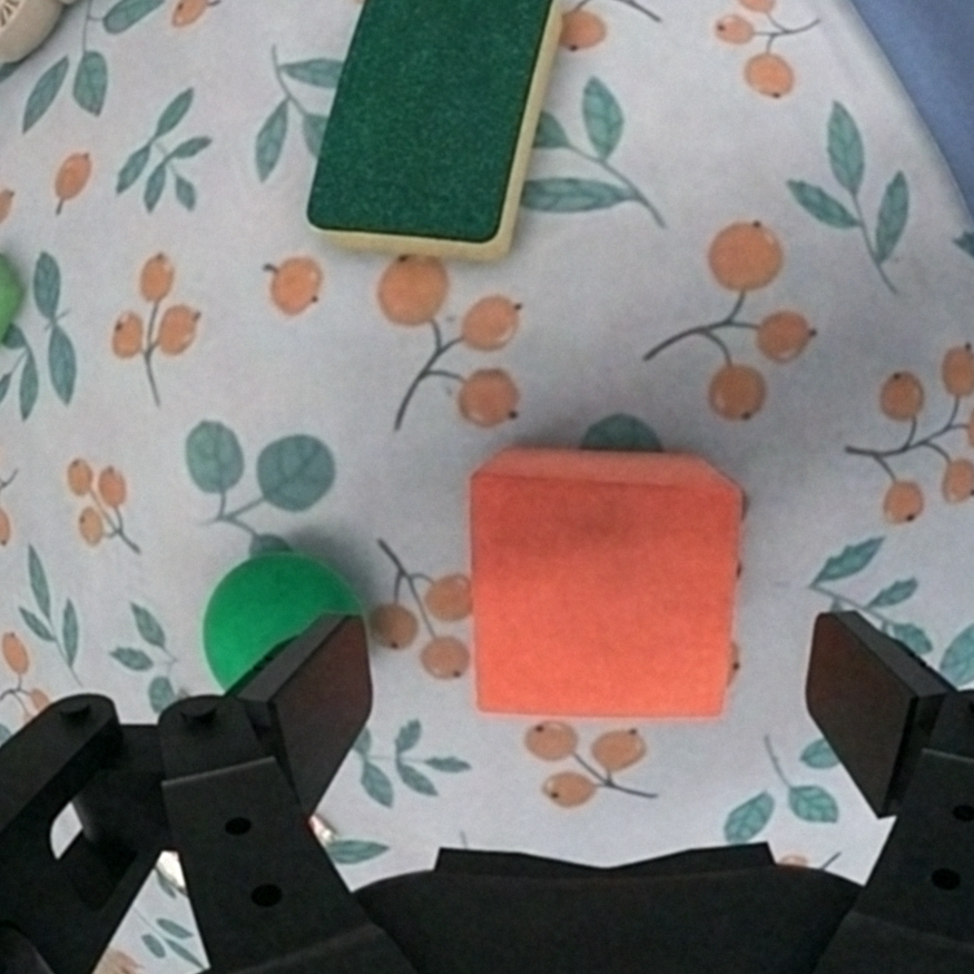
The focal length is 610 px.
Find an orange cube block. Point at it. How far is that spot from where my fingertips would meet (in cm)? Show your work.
Where the fingertips would meet: at (590, 653), depth ≈ 11.4 cm
Orange cube block: at (587, 626), depth ≈ 15.8 cm
Ahead = object depth - fingertip depth = 15.8 - 11.4 = 4.4 cm
Right of the fingertips ≈ 0.0 cm
Down from the fingertips ≈ 0.7 cm
Straight-line distance = √(ahead² + right² + down²) = √(4.4² + 0.0² + 0.7²) = 4.5 cm
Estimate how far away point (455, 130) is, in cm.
17.0
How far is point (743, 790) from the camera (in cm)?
24.0
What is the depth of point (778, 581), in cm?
22.6
